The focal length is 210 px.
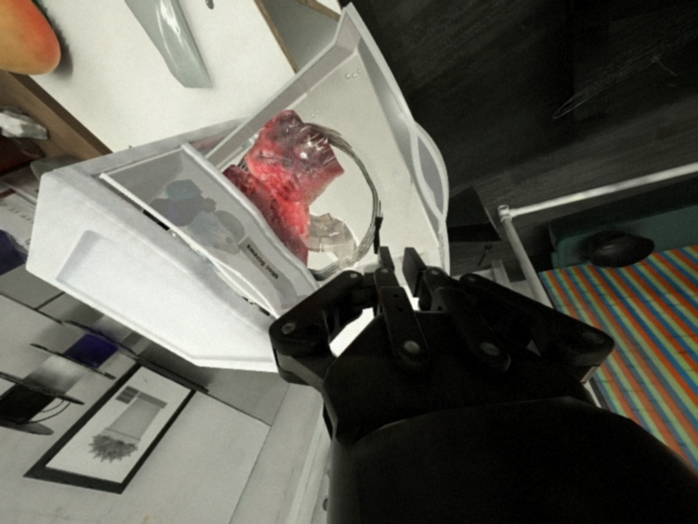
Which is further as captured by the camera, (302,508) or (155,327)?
(302,508)

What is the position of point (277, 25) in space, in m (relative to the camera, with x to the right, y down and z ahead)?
(-0.081, -0.267, 0.237)

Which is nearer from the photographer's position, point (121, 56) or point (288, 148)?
point (288, 148)

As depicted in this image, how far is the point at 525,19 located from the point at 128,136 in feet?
3.481

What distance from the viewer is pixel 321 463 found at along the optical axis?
1008 millimetres

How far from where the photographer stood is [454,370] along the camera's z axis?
6.8 centimetres

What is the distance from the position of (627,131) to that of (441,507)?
4.215ft

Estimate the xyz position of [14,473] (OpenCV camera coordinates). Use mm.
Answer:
(-935, 590, 585)

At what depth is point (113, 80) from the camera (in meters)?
0.227

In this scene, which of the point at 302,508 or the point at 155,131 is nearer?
the point at 155,131

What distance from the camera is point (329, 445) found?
107.3 centimetres

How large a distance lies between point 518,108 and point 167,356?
1.707m

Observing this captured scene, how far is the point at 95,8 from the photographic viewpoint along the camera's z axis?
188mm

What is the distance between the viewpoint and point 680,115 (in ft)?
2.224

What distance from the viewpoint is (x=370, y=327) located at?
86mm

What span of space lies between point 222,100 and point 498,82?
37.61 inches

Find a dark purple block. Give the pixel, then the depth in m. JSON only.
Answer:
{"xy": [89, 352], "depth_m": 0.585}

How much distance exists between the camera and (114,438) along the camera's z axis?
72.9 cm
